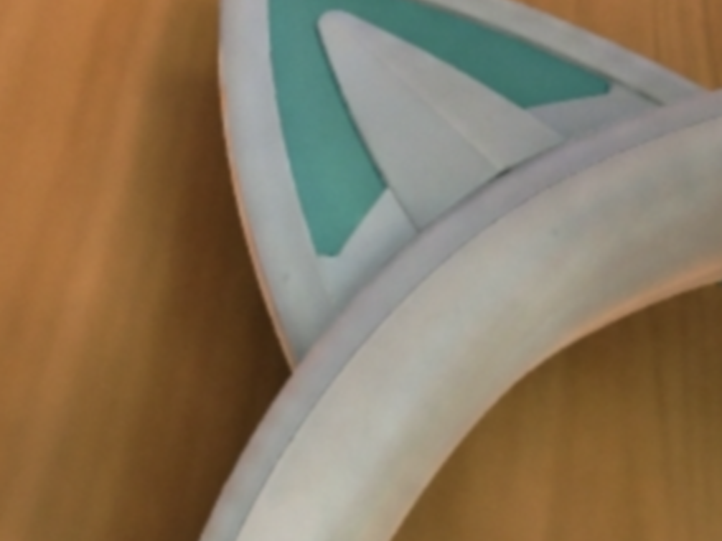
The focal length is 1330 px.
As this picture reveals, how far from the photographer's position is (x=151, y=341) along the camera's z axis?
5.45 inches

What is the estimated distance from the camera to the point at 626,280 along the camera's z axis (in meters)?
0.134

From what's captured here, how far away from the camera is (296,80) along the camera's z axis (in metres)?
0.133

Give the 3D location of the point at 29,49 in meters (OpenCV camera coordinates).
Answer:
(-0.038, -0.025, 0.151)

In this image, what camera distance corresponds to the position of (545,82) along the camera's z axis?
0.451 feet

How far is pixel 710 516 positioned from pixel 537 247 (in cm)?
4.7

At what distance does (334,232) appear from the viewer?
0.123m

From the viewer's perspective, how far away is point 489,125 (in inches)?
5.15

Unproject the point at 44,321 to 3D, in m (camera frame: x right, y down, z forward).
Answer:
(-0.033, 0.005, 0.135)

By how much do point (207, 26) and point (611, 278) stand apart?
0.196 ft

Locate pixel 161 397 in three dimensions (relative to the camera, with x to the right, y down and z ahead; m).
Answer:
(-0.021, 0.013, 0.136)

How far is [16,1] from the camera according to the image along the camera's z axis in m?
0.154

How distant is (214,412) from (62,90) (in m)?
0.042

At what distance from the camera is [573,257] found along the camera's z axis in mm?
125

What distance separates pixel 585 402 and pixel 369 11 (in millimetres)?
50

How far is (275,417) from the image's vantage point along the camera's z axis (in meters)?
0.108
